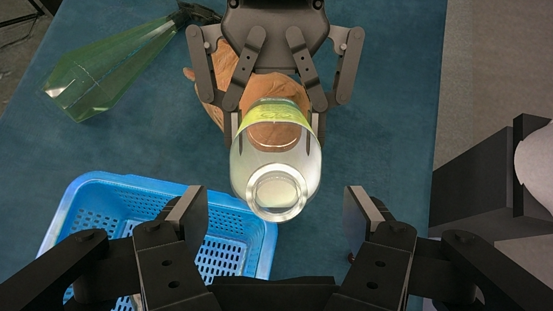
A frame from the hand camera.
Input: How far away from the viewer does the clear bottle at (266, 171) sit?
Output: 0.171 m
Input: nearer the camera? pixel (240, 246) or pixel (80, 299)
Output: pixel (80, 299)
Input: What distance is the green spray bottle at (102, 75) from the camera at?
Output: 0.506 m
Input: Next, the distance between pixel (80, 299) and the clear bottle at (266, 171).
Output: 0.095 m
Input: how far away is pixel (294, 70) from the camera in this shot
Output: 0.264 m
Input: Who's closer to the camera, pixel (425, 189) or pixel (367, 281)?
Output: pixel (367, 281)
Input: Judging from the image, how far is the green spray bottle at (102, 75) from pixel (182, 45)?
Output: 0.157 m
